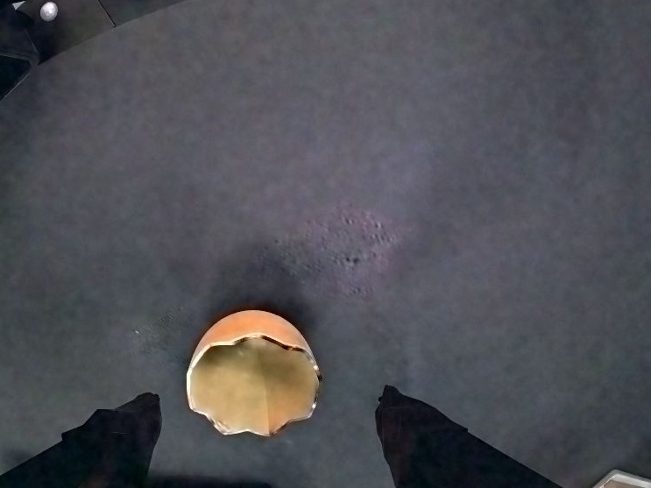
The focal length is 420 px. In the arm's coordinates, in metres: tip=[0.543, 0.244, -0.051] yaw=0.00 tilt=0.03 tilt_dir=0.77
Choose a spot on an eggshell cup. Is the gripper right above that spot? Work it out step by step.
Eggshell cup: pixel (265, 356)
Where the gripper would land: (265, 328)
Gap right in the image ≈ 0.000 m
Gap up in the image ≈ -0.012 m
Image right, in the arm's axes = (cos(yaw), sin(yaw)) = (cos(0.00), sin(0.00)) = (1.000, 0.000)
Image up, in the arm's axes = (-sin(yaw), cos(yaw)) = (0.000, 1.000)
Move = gap right × image right + gap up × image up = 0.000 × (1.000, 0.000) + (-0.012) × (0.000, 1.000) = (0.000, -0.012) m
New position = tip + move = (0.543, 0.244) + (0.000, -0.012) = (0.543, 0.232) m
Distance to move = √(0.000² + (-0.012)²) = 0.012 m
Lined up (within 0.02 m)? 0.012 < 0.02, so yes
